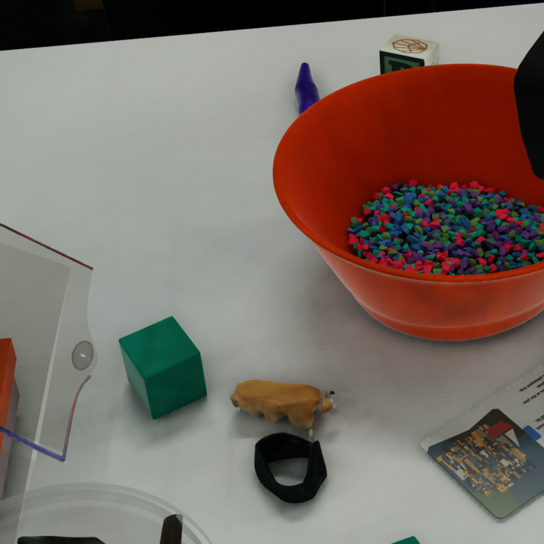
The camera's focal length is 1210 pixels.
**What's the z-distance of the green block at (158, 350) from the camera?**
around 56.0 centimetres

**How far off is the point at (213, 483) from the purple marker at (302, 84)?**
around 30.6 centimetres

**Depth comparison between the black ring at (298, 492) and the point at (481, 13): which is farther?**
the point at (481, 13)

